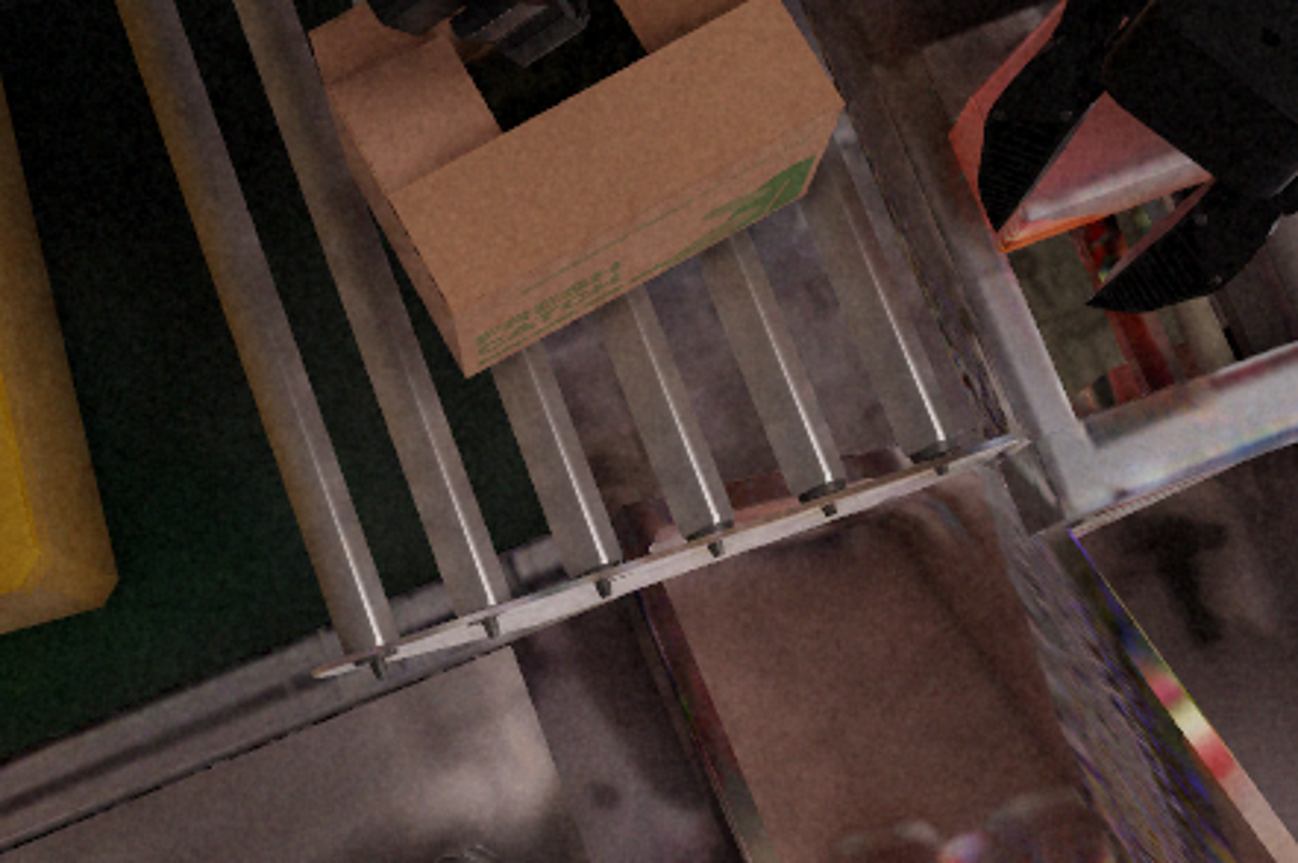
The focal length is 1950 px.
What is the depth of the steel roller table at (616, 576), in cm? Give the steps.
Real size: about 32.0 cm
Edge pixels: (350, 671), (1027, 430)
Apparent size = sqrt((1027 - 350)^2 + (671 - 430)^2) = 719 px
Distance from the camera = focal length * real size / apparent size = 1950 * 32.0 / 719 = 86.8 cm
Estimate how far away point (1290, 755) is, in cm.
136.7
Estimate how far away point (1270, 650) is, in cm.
138.0
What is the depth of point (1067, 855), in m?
1.360
